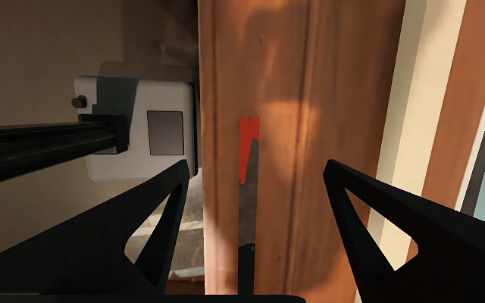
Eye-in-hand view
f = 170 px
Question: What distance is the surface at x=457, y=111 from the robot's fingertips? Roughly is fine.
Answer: around 24 cm

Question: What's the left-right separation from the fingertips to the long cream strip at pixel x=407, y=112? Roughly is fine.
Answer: right: 15 cm

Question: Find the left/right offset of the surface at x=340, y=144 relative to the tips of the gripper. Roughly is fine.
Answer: right: 10 cm

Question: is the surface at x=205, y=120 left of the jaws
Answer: yes

